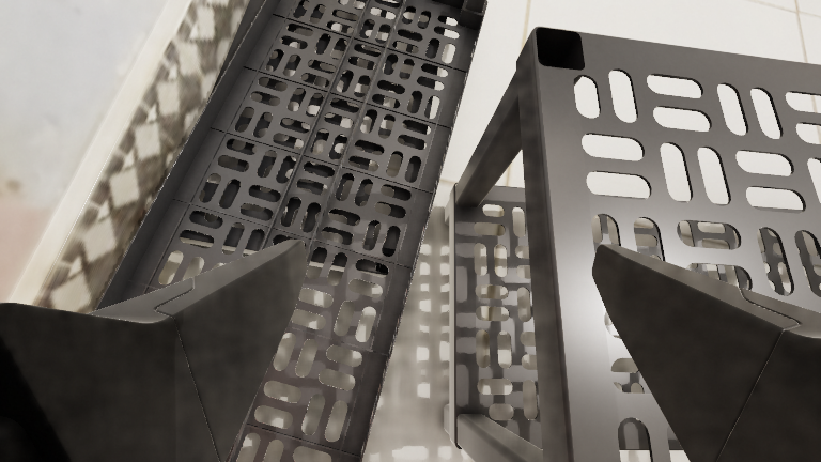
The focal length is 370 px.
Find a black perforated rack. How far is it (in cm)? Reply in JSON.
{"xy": [278, 14], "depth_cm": 39.3}
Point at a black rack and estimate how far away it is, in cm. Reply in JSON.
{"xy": [578, 371], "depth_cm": 12.9}
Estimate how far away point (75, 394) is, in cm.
4.5
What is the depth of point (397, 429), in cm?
32.4
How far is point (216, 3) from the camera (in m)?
0.366
